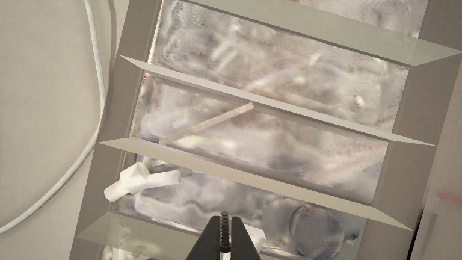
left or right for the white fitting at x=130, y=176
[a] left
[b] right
[a] left
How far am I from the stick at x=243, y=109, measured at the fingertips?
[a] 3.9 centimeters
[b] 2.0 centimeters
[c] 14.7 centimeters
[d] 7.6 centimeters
[d] 7.6 centimeters
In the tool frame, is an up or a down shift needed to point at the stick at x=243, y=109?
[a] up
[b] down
[a] up
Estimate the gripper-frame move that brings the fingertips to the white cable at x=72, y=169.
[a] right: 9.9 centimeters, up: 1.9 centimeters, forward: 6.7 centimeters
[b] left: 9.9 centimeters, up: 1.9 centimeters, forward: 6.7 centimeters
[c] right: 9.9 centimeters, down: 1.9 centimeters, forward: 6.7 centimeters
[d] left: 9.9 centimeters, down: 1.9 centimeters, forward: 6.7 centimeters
[d] left: 9.9 centimeters, down: 1.9 centimeters, forward: 6.7 centimeters
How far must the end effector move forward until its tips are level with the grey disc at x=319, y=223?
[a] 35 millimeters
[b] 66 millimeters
[a] 35 millimeters
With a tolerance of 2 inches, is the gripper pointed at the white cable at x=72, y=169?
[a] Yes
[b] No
[b] No
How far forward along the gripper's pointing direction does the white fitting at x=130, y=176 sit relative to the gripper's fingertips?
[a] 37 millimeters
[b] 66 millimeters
[a] 37 millimeters
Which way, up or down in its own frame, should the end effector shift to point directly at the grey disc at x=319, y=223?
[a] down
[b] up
[a] down
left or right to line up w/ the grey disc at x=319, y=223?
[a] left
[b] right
[b] right
